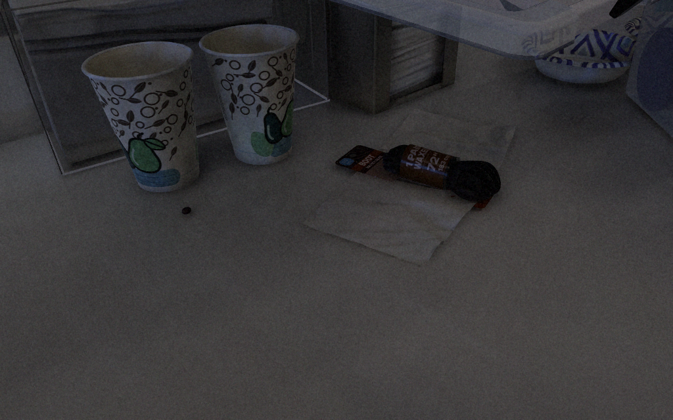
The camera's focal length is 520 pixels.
How distant is the white paper napkin at (x=411, y=228) from the paper cup at (x=142, y=103), in centimetres? Answer in JSON.
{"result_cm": 23.5}
What is the true 3D distance from pixel (x=591, y=33) to the brown packet at (x=470, y=175), in centimetres? Answer in JSON.
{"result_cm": 42.4}
If I'm looking through this camera, how far away is the white paper napkin at (x=411, y=228), in centimetres? Answer in JSON.
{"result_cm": 41.6}
Tell me how far into the scene the paper cup at (x=142, y=103) sits, measured from the camera. In centimetres, please. Answer in JSON.
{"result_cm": 41.2}
does pixel (x=553, y=176) sit further than 80cm away from the lens
Answer in JSON.
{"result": false}
Tell me how far into the scene the brown packet at (x=470, y=175) sits, measured from the camera. In centimetres, please. Answer in JSON.
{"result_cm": 43.4}
